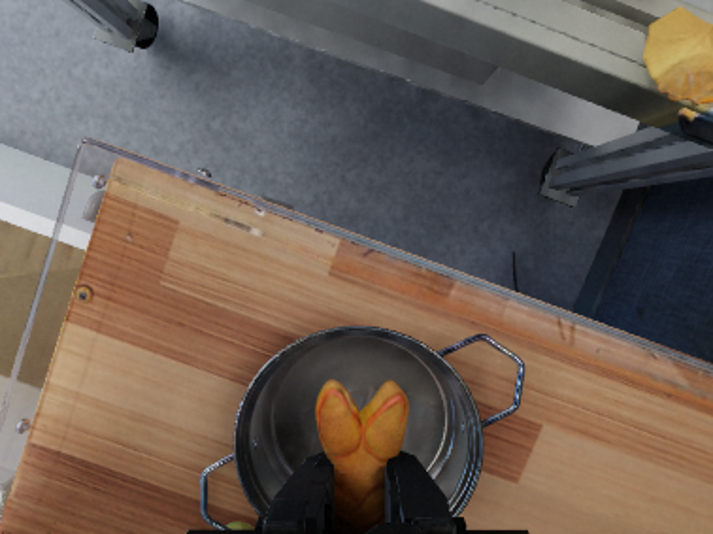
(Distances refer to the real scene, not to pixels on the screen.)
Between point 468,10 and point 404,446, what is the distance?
0.645 ft

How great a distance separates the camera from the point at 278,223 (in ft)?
0.78

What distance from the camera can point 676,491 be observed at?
24.3cm

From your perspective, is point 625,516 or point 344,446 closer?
point 344,446

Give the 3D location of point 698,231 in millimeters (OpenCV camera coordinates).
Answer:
(382, -39, 583)

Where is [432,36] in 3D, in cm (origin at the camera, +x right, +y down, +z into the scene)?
(3.8, -11.4, 26.6)

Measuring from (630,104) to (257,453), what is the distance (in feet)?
0.79

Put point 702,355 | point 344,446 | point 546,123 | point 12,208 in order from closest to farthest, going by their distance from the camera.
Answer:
point 344,446 → point 12,208 → point 702,355 → point 546,123

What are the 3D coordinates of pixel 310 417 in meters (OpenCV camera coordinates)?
(-0.022, 0.070, 0.241)

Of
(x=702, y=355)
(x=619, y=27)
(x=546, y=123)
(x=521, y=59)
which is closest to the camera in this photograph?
(x=619, y=27)

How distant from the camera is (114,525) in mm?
248

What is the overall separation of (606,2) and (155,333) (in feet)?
0.82

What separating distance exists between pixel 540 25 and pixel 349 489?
0.680 ft

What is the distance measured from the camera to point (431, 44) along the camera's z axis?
523 millimetres

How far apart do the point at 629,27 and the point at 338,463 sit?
0.719 feet

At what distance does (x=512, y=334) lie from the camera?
0.782 feet

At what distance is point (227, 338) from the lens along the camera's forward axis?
9.46 inches

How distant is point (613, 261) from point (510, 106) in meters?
0.29

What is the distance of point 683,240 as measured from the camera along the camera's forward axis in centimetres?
60.4

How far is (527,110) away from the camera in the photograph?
593 millimetres

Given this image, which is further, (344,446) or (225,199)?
(225,199)

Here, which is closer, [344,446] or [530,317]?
[344,446]

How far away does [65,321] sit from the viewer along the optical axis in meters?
0.24
